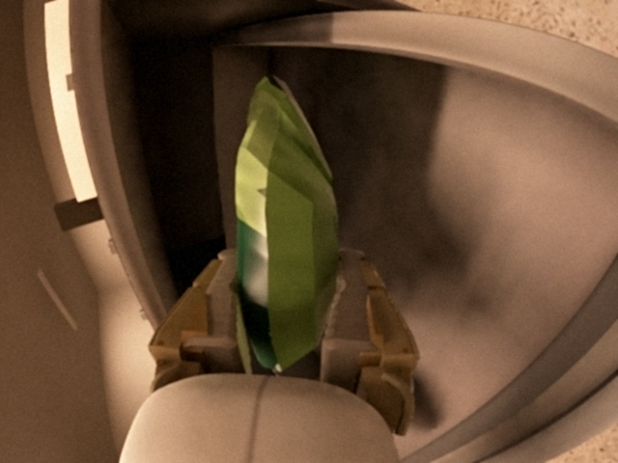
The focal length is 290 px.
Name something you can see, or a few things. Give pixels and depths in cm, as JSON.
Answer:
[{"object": "green chip bag", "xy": [277, 162], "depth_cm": 13.1}]

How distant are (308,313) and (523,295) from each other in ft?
0.490

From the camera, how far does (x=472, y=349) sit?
0.201 m

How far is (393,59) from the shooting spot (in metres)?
0.198

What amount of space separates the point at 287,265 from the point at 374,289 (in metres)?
0.041

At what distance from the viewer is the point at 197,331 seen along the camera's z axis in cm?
8.9

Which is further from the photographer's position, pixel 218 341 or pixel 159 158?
pixel 159 158

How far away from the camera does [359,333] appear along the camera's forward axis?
0.300 ft

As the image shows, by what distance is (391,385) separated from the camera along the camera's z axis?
0.079 metres

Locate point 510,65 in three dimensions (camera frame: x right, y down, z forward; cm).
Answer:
(6.5, -5.3, 6.5)

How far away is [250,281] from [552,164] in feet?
0.578

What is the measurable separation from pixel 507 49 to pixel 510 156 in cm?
10.2

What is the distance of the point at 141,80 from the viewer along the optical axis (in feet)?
1.629

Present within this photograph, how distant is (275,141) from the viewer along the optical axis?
0.143 meters

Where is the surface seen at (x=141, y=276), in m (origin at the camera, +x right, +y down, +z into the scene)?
(-0.129, 0.034, 0.194)

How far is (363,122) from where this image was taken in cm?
25.4

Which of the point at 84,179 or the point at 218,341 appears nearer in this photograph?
the point at 218,341

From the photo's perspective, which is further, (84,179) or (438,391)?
(84,179)
